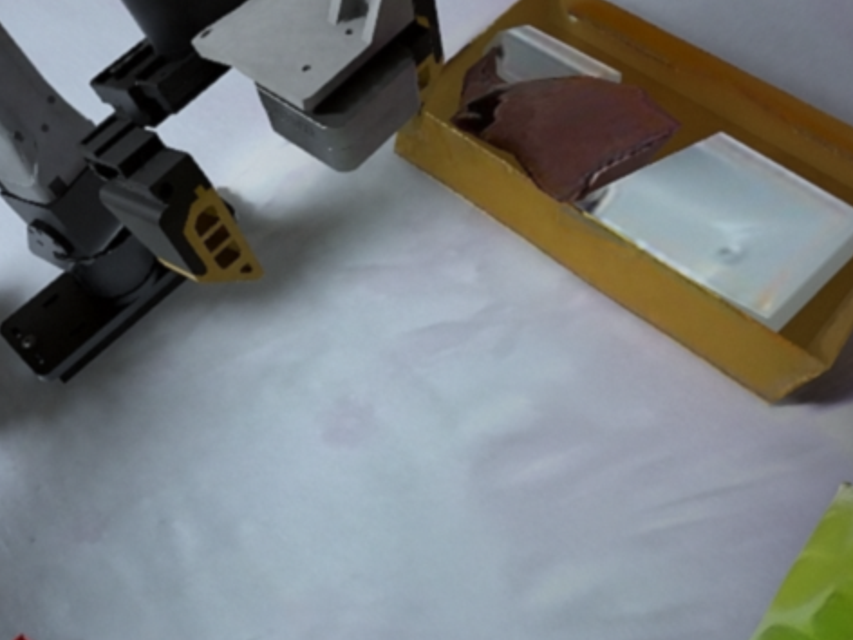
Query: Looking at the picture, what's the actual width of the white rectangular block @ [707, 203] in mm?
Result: 147 mm
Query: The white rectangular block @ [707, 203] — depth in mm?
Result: 681 mm
